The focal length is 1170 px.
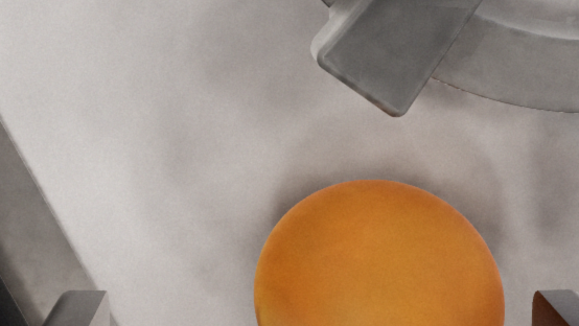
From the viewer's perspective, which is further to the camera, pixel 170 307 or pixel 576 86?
pixel 170 307

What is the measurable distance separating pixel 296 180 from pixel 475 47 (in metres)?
0.04

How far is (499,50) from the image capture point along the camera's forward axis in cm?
19.5

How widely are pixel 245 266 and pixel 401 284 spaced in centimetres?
4.9

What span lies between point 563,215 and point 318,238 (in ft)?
0.18

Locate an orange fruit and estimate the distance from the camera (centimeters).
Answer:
[381, 298], 18.0 centimeters

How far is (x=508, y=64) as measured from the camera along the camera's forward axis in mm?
196

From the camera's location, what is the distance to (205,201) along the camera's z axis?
21.8cm

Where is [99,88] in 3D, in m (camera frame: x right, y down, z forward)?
(-0.034, -0.013, 0.211)

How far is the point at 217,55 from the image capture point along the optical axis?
0.684 feet

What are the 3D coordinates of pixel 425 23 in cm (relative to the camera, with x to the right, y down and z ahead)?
(2.1, -2.1, 18.0)

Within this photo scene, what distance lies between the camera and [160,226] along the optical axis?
0.22 metres

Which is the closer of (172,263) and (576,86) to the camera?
(576,86)

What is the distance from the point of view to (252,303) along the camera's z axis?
22.5cm

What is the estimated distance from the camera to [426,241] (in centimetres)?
18.5

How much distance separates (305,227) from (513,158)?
1.86 inches

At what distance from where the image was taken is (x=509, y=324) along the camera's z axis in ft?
0.74
